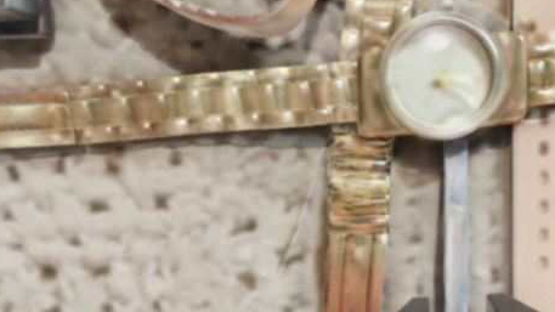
Question: How long would a straight line from the silver tweezers at [451, 214] to the gold watch at [451, 88] be? (in millimeters) Tell me briefly.
Answer: Straight line: 33 mm.

Question: What is the distance between the camera and the gold watch at [451, 88]? (in millimeters) Tell me briefly.
Answer: Roughly 115 mm.

Question: Where along the depth axis is the silver tweezers at [451, 214], counting from the camera? (in millimeters) Tell me briefly.
Answer: Estimated at 121 mm.

Question: What is the range offset of pixel [108, 285] behind pixel [541, 305]? (in millimeters) Tell me briefly.
Answer: Around 40 mm, I think.

Question: How far is pixel [108, 285] from pixel [483, 3]? (in millimeters) Tell me briefly.
Answer: About 133 mm.

Question: Where along the depth axis is pixel [374, 126], counting from the camera? (in millimeters) Tell me briefly.
Answer: Around 123 mm.

Question: Which is closer to where the photo was taken from, pixel [68, 38] or pixel [483, 3]? Answer in a sentence.
Answer: Pixel [483, 3] is nearer.

Question: Calculate the distance from pixel [374, 126] to pixel [68, 38]. (in millimeters) Tell me briefly.
Answer: Approximately 88 mm.

